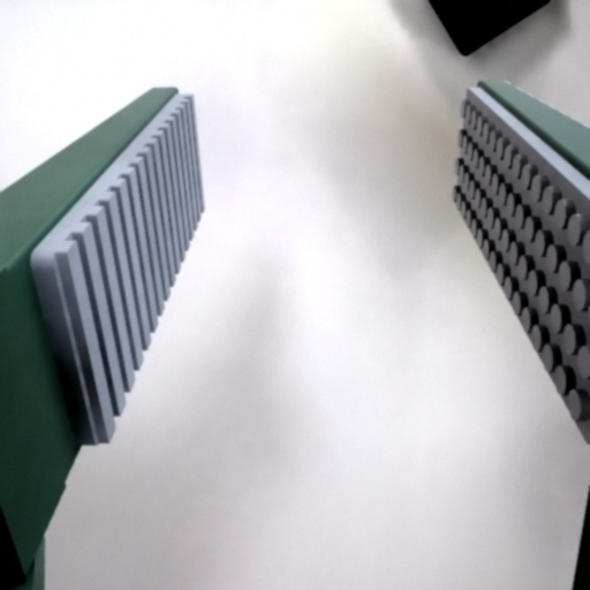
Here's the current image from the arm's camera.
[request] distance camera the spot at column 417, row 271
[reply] roughly 264 mm
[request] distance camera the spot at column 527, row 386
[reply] roughly 287 mm
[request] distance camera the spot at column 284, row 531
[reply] roughly 213 mm
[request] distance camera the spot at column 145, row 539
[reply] roughly 189 mm
